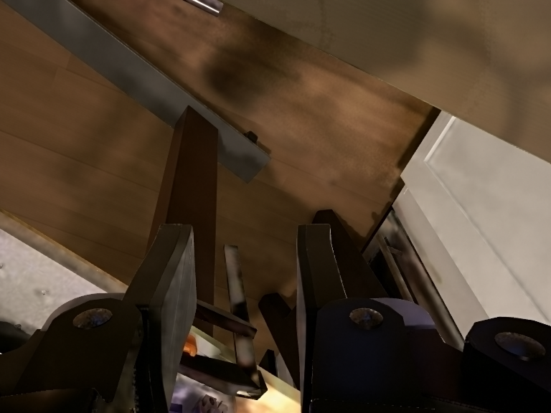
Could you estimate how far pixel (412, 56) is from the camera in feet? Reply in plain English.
1.1 ft, roughly.

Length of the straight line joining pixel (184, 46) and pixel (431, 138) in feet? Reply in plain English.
Around 1.8 ft, point to point.

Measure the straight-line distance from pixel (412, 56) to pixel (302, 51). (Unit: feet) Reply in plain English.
It comes to 3.1 ft.

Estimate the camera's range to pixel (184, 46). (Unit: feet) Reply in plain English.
The camera is 4.0 ft from pixel (184, 46).

